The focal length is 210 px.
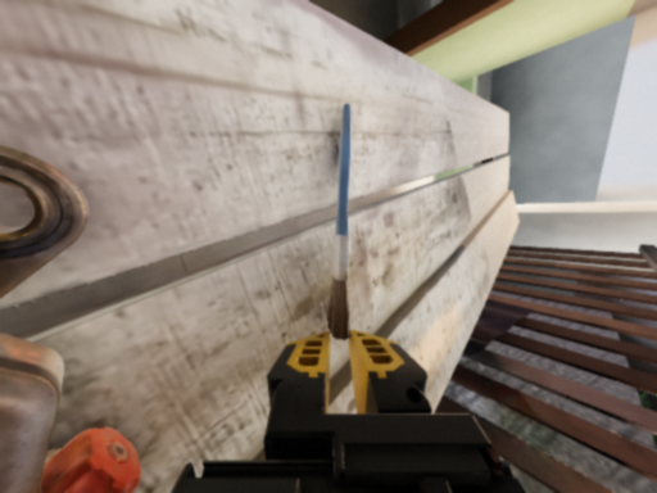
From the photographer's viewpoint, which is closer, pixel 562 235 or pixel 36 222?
pixel 36 222

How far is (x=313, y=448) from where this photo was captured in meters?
0.072

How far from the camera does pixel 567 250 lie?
982mm

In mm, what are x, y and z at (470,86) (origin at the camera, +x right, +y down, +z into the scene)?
(974, -1098, 1443)

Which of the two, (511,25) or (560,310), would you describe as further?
(511,25)

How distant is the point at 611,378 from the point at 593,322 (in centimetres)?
19.9

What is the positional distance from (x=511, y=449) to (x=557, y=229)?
1.119 meters

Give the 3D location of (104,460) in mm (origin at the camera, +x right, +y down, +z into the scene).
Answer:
(-78, 74, 73)

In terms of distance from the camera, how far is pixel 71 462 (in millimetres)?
70

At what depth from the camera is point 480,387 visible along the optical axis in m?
0.467

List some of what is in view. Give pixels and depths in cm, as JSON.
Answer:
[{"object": "blue handled paint brush", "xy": [335, 325], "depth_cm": 14.6}]

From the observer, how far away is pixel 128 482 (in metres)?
0.075

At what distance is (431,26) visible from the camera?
34.80 inches

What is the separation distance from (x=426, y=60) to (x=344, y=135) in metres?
1.383

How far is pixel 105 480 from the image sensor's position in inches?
2.75

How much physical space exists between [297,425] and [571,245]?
4.913 feet

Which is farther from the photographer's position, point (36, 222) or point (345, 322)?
point (345, 322)

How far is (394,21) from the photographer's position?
117.5 cm
